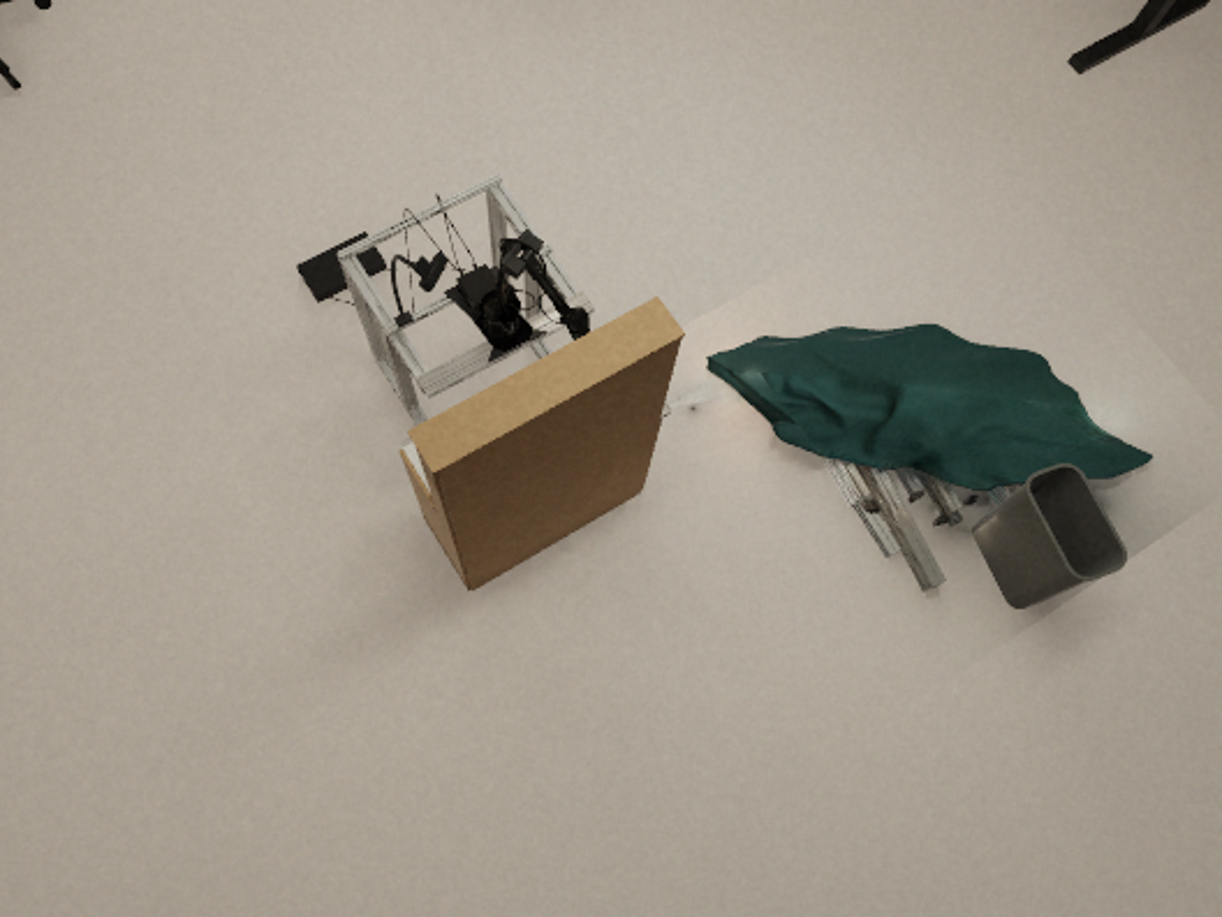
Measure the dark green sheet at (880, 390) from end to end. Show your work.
True span ≈ 141.2 cm
Edge pixels: (712, 354), (1135, 446)
Span in the image = √((1135 - 712)² + (446 - 354)²) = 433 px
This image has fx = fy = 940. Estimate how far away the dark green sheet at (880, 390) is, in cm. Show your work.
Depth = focal length × true span / span in the image = 940 × 141.2 / 433 = 306.5 cm
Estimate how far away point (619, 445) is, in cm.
241.4
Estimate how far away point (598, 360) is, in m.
1.995
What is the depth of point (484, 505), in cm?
223.9
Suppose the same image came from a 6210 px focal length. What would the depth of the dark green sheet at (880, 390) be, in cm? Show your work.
Depth = focal length × true span / span in the image = 6210 × 141.2 / 433 = 2025.1 cm
